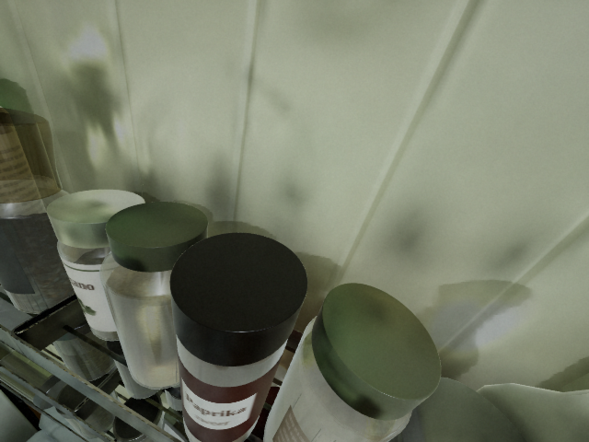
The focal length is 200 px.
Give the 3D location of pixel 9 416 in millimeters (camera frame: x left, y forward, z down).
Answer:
(744, 534, 510)

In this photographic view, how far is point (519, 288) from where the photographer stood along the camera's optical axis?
107 millimetres

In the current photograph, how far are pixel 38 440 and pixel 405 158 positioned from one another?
1057 millimetres

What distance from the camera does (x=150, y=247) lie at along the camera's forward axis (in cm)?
8.4

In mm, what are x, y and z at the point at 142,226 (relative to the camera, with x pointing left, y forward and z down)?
(69, 93, 3)

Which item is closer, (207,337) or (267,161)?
(207,337)

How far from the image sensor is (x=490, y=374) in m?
0.134

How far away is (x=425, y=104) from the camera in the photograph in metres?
0.088

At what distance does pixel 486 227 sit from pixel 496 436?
81 mm

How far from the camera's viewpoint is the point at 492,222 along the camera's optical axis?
0.098 metres

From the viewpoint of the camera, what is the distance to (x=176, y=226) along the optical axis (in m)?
0.098

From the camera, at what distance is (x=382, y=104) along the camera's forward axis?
92 mm

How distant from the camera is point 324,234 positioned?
12.9cm

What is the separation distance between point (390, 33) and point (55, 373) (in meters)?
0.258

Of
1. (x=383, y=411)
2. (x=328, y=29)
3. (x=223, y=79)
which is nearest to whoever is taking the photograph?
(x=383, y=411)

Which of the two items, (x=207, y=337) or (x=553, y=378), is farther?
(x=553, y=378)

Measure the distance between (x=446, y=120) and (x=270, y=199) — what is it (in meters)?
0.096

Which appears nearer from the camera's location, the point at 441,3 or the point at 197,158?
the point at 441,3

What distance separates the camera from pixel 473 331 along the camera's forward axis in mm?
125

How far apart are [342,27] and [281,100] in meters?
0.038

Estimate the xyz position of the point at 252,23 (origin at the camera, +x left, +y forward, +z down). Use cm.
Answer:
(2.0, 9.6, -9.3)

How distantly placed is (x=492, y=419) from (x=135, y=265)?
0.501 feet

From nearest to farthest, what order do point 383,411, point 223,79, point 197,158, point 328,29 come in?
point 383,411, point 328,29, point 223,79, point 197,158
